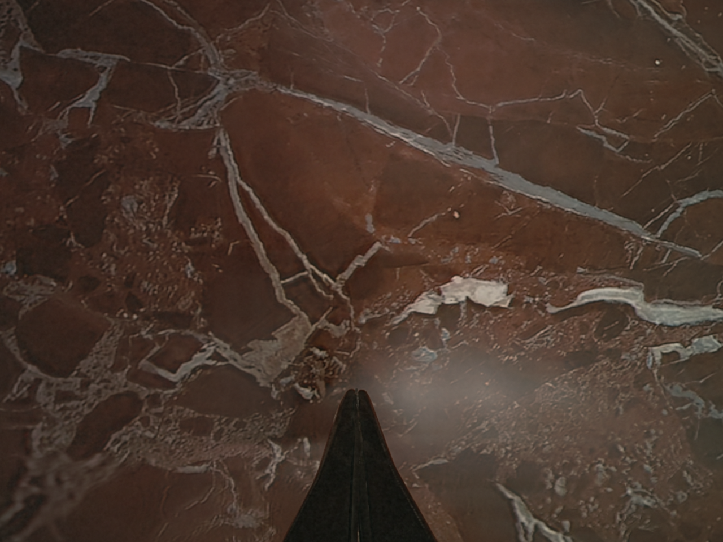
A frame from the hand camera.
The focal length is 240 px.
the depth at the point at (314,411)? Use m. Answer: 0.109 m
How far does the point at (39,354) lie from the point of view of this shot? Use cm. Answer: 10.4 cm
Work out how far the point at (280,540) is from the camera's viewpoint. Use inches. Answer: 4.3 in
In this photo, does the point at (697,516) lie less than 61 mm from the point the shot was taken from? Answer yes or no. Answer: no
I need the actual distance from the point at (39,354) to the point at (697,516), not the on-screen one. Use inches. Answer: 12.2 in
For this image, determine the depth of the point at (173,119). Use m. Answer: 0.105 m
